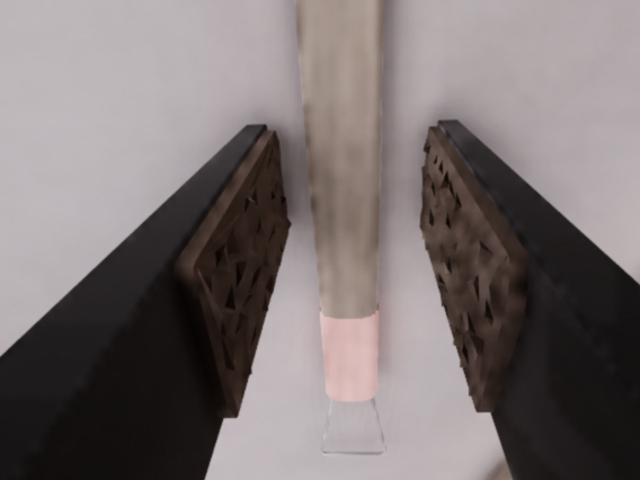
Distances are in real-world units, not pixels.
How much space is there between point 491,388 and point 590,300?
0.067ft

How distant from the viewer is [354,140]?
0.068m

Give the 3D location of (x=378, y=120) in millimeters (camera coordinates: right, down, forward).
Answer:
(11, -22, 67)

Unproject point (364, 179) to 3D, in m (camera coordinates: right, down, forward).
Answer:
(0.009, -0.012, 0.072)

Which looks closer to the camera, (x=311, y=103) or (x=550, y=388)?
(x=550, y=388)

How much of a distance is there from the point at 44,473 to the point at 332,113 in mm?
57

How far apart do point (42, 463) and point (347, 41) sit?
0.060 m

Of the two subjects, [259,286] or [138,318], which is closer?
[138,318]

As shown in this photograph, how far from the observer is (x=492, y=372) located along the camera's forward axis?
1.68 inches

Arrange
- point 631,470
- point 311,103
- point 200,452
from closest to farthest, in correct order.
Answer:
point 631,470
point 200,452
point 311,103

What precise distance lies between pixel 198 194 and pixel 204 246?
1.1cm

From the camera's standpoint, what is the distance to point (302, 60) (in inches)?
2.46

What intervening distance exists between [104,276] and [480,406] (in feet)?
0.145

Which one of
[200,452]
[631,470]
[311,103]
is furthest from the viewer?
[311,103]

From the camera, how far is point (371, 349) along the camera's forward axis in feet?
0.327

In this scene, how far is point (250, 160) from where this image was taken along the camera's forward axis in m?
0.061

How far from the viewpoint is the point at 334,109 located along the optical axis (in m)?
0.065

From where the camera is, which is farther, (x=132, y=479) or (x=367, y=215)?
(x=367, y=215)

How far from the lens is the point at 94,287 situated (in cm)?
3.5

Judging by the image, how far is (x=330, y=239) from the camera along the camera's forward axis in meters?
0.081

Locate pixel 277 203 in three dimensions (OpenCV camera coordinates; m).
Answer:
(-0.008, -0.008, 0.075)

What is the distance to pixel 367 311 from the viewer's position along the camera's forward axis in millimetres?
92
